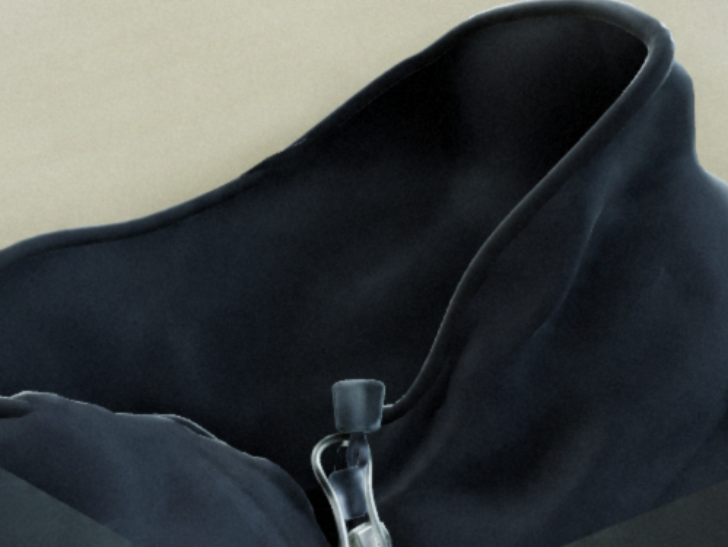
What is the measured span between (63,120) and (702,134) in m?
0.173

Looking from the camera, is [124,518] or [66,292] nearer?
[124,518]

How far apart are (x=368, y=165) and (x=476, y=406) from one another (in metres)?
0.097

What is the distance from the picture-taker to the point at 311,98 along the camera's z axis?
0.829 feet

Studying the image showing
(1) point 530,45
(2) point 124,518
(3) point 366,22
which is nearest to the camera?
(2) point 124,518

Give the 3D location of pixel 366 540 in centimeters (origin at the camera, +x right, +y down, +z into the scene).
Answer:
(0.0, 4.3, 15.0)

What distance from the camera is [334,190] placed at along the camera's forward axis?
23.4 centimetres

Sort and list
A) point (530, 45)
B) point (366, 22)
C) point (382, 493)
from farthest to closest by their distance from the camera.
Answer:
point (366, 22), point (530, 45), point (382, 493)

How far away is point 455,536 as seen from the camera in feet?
0.517

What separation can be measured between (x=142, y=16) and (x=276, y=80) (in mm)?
45

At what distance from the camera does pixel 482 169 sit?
0.234m

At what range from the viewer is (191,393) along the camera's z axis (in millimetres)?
189

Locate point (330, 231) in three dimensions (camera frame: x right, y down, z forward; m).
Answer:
(-0.008, -0.010, 0.228)

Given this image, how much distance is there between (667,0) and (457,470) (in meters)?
0.187

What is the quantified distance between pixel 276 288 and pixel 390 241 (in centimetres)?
3.3

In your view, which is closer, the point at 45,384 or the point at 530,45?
the point at 45,384

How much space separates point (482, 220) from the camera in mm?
229

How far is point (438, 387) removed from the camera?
0.541ft

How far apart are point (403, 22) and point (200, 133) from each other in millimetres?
71

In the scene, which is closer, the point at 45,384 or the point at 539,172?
the point at 45,384

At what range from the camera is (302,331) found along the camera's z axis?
0.695 ft

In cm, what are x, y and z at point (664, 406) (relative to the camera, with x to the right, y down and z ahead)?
(5.0, 2.2, 15.6)

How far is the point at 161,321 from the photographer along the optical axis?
0.636 ft
